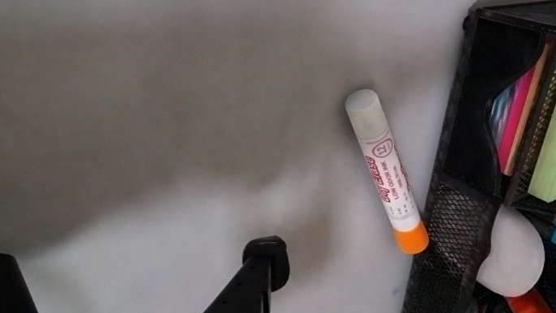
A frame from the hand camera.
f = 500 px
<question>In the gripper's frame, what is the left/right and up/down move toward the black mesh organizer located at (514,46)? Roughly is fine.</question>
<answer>10 centimetres right and 6 centimetres up</answer>
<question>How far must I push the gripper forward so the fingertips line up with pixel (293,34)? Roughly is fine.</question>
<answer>4 centimetres</answer>
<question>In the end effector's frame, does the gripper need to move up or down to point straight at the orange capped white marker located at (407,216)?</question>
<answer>down</answer>
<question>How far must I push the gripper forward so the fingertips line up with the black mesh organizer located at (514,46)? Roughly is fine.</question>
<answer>8 centimetres</answer>
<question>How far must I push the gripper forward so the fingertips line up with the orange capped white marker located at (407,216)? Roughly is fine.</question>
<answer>7 centimetres</answer>
